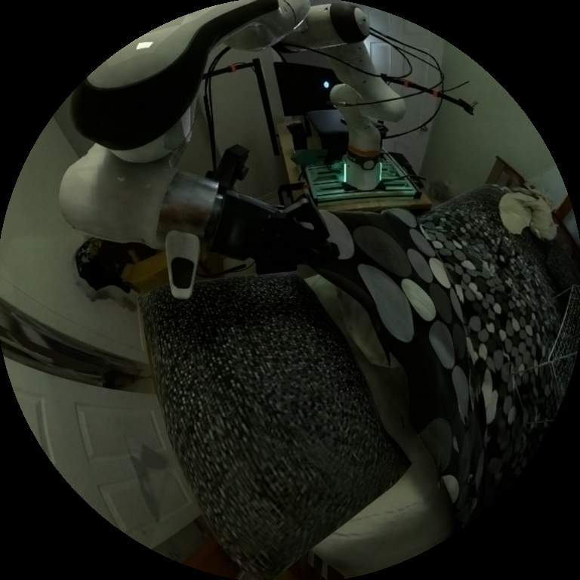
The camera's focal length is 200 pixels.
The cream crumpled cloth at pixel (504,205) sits 56.2 cm from the camera.
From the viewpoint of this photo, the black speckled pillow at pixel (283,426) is 25.3 cm away.
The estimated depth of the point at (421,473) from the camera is 28.8 cm.
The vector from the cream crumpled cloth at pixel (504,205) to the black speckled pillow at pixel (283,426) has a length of 133.6 cm.
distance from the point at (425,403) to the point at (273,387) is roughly 24.4 cm
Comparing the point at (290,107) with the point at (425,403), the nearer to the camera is the point at (425,403).
